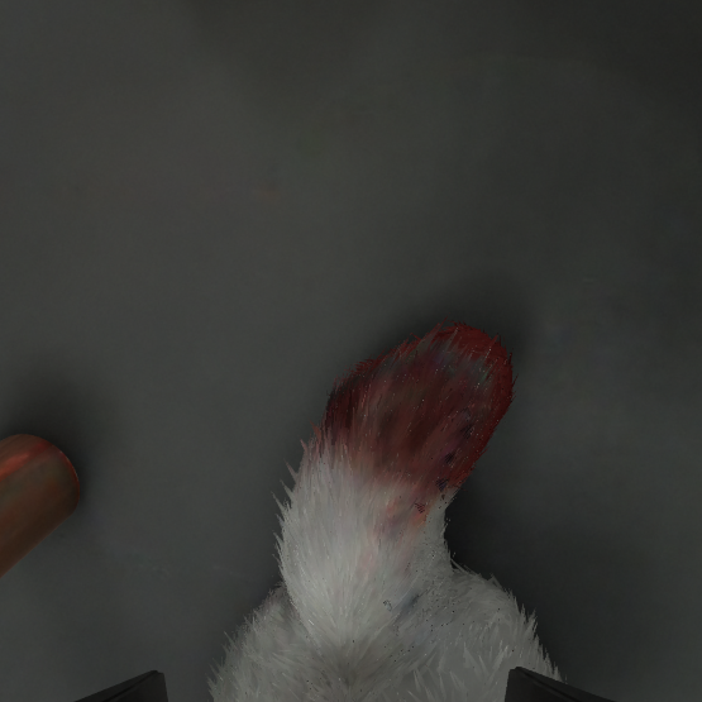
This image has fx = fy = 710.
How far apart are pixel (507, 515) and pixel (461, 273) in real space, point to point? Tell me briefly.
roughly 9.5 cm
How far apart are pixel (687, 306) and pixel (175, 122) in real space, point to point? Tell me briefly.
roughly 18.6 cm
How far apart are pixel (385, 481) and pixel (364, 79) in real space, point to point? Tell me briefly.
roughly 13.1 cm
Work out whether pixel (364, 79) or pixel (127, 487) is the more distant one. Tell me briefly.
Pixel (127, 487), I'd say.
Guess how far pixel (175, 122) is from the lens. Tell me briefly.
The camera is 25.1 cm from pixel (175, 122).
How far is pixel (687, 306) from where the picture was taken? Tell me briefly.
It's roughly 23.5 cm from the lens.
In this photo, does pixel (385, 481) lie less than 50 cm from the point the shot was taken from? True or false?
true
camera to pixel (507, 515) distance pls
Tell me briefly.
27.0 cm or so.
